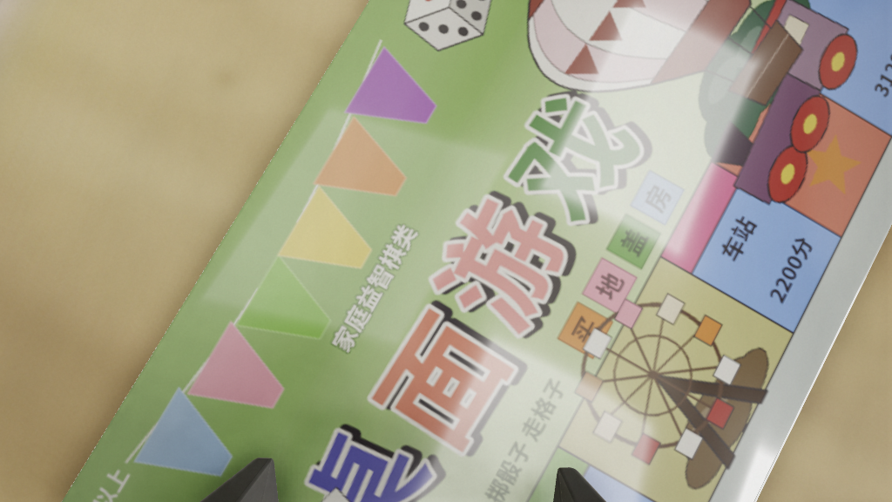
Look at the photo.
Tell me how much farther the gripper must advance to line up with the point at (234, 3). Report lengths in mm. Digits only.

82

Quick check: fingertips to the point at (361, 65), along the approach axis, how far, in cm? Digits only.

4.9

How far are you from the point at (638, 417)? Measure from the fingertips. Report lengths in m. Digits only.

0.045

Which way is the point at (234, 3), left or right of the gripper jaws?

left

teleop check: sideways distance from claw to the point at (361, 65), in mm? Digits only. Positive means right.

-13

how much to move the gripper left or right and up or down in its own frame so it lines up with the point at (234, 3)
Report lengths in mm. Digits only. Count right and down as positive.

-49, -78

